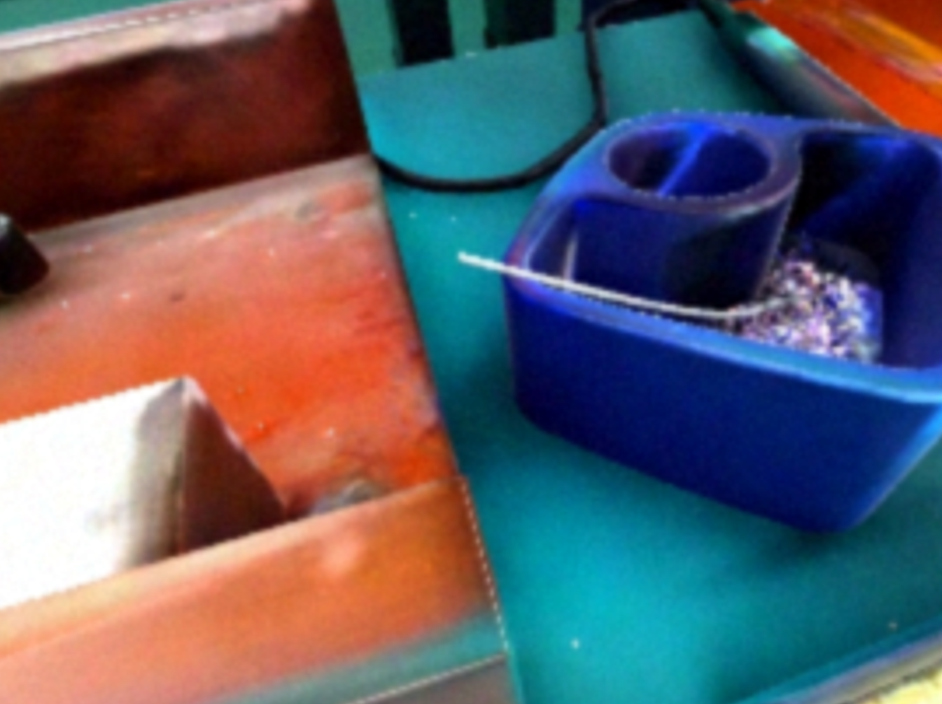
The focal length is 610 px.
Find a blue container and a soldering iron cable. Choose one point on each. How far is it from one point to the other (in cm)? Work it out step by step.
Blue container: at (726, 397), depth ≈ 9.2 cm
Soldering iron cable: at (541, 166), depth ≈ 18.5 cm
Gap across the image ≈ 5.7 cm
Depth gap = 18.5 − 9.2 = 9.3 cm
Straight-line distance = √(gap across the image² + depth gap²) = √(5.7² + 9.3²) = 10.9 cm
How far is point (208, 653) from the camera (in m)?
0.048
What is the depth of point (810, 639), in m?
0.099
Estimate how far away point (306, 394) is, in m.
0.121
